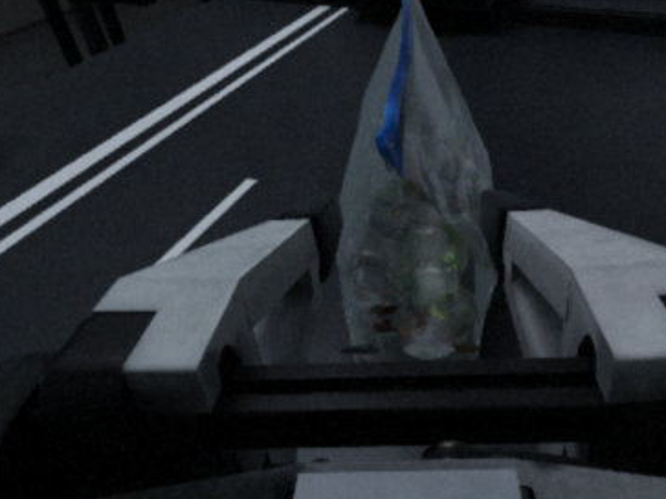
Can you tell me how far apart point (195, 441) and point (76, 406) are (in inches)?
0.76

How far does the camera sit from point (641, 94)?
40.3 centimetres

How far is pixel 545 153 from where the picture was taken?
0.365 meters

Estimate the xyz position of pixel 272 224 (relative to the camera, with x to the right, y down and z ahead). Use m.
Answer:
(-0.015, -0.008, 0.145)

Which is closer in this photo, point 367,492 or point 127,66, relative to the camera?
point 367,492

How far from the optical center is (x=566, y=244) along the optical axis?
4.18 inches

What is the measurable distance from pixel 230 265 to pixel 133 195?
0.316 meters

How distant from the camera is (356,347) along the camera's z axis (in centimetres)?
24.3

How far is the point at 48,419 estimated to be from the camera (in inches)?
3.83

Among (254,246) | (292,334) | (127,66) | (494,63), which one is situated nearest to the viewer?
(254,246)

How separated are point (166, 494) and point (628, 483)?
0.186 feet

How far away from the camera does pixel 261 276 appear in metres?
0.115

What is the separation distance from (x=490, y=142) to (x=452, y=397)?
32.9 cm

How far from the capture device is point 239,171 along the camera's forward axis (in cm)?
40.4

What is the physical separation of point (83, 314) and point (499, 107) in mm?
332

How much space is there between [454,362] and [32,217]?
0.382 m

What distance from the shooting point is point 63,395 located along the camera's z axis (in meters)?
0.095

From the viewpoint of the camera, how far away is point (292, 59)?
0.545 metres

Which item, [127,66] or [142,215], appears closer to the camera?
[142,215]

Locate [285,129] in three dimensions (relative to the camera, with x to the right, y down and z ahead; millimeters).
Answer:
(-38, -105, 441)

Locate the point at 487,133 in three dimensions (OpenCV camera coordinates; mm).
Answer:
(124, -94, 394)

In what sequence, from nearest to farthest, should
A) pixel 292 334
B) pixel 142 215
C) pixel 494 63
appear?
pixel 292 334, pixel 142 215, pixel 494 63

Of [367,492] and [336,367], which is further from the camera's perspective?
[336,367]
